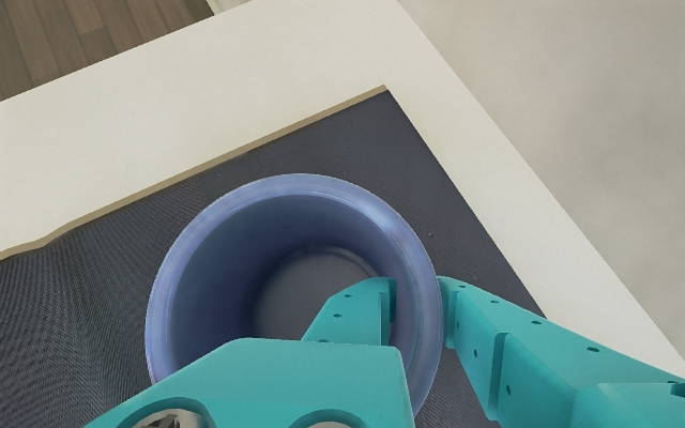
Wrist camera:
### What's the depth to the spot at (100, 271)? Roughly is fine. Spell it out.
Eighteen centimetres

### how far is it the spot at (427, 406) to the spot at (19, 270)
Roughly is fine. Spell it out.
Twenty-two centimetres

### What's the depth of the spot at (483, 92) in this frame? Roughly is fine. Spell it out.
Twenty-one centimetres

### what depth is the spot at (532, 155) at
Roughly is fine. Spell it out.
Twenty centimetres

### Distance of the spot at (128, 352) from the lens? Roughly is fine. Spell it out.
Seventeen centimetres

